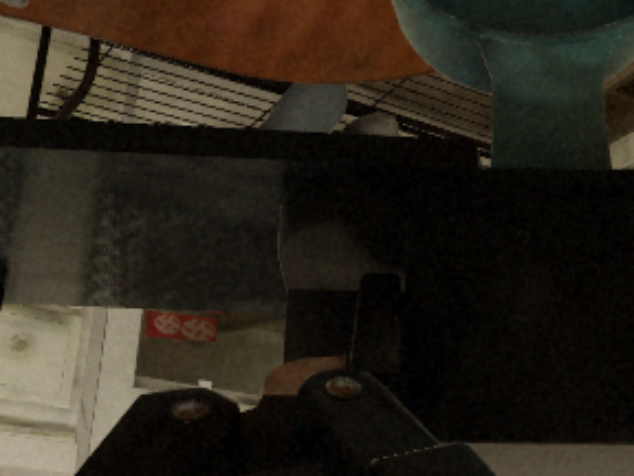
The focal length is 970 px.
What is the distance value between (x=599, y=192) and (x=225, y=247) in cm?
7.6

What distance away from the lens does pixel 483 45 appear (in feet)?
0.643

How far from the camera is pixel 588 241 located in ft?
0.504

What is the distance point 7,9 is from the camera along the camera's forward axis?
0.575 m

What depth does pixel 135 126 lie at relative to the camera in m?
0.164

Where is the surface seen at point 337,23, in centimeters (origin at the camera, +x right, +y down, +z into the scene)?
(1.3, -12.5, 56.8)

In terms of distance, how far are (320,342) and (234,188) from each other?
35 millimetres

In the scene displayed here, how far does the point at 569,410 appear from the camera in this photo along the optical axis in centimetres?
14.3

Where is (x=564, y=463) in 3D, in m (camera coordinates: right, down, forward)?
(0.040, 0.037, 0.155)

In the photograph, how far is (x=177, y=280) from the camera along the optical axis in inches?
8.44

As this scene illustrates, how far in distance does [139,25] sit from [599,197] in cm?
46.6

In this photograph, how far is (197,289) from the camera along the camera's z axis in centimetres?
21.9

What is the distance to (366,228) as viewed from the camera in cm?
16.1

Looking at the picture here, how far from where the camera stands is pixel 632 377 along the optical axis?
0.474ft

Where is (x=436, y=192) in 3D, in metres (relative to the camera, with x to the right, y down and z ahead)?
(0.020, -0.007, 0.159)
